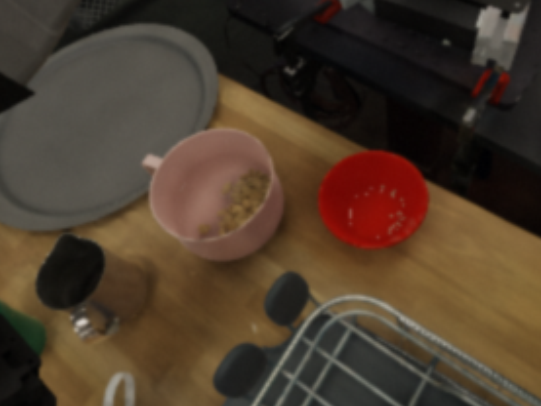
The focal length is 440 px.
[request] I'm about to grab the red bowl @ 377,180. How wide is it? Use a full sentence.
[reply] The width of the red bowl @ 377,180 is 11.2 cm.
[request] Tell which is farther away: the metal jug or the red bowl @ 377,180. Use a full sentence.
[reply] Of the metal jug and the red bowl @ 377,180, the one farther from the camera is the red bowl.
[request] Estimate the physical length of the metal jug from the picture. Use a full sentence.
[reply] The estimated length of the metal jug is 10.2 cm.
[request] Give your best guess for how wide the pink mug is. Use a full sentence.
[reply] The width across the pink mug works out to 12.4 cm.
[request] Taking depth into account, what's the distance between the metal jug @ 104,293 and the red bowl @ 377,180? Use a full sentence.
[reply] The distance of the metal jug @ 104,293 from the red bowl @ 377,180 is about 29.7 cm.
